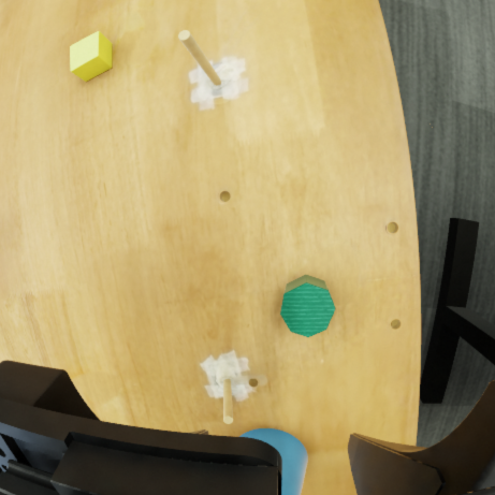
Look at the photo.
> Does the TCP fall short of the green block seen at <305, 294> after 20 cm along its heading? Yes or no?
No.
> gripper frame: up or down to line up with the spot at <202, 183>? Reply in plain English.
In the gripper's frame, the vertical direction toward the spot at <202, 183> is up.
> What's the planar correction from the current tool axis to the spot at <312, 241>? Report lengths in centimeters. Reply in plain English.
The alignment correction needed for the spot at <312, 241> in the gripper frame is 2.4 cm to the right and 5.8 cm up.
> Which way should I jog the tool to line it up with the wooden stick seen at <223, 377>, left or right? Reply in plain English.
Relative to the end effector, the wooden stick seen at <223, 377> falls on the left.
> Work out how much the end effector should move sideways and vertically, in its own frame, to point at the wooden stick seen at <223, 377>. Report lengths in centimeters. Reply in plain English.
The alignment correction needed for the wooden stick seen at <223, 377> in the end effector's frame is 5.1 cm to the left and 5.4 cm down.
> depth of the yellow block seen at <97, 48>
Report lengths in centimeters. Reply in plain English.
From the lens, the yellow block seen at <97, 48> is about 19.5 cm away.
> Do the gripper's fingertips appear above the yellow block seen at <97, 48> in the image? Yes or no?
No.
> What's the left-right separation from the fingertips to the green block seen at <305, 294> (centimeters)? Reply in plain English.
Seen from the wrist camera, the green block seen at <305, 294> is offset from the fingertips by 1.7 cm to the right.
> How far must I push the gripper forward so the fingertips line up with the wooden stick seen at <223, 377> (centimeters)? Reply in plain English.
The fingertips would come level with the wooden stick seen at <223, 377> after a forward move of 11.6 cm.
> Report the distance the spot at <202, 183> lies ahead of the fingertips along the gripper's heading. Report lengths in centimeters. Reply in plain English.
The remaining forward travel before the fingers are even with the spot at <202, 183> is 15.5 cm.
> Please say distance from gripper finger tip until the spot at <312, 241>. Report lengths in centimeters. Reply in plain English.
The separation between the fingertips and the spot at <312, 241> measures 15.6 cm.
